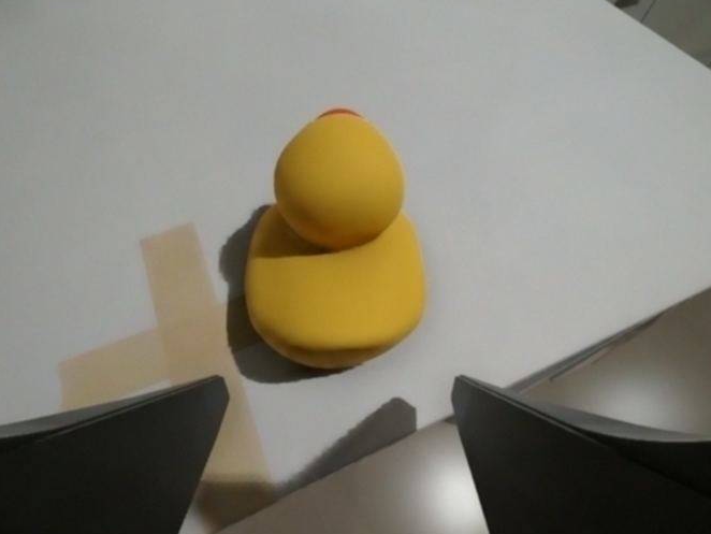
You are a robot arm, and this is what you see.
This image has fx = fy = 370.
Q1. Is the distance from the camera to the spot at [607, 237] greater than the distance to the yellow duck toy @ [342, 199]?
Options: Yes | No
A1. Yes

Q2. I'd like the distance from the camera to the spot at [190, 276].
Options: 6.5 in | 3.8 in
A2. 6.5 in

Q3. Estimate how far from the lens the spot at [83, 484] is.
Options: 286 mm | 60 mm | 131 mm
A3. 60 mm

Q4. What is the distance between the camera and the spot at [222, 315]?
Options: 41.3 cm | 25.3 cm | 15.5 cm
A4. 15.5 cm

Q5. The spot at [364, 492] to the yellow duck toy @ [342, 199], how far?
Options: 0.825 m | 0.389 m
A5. 0.825 m

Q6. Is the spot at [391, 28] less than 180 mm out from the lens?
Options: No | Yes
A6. No

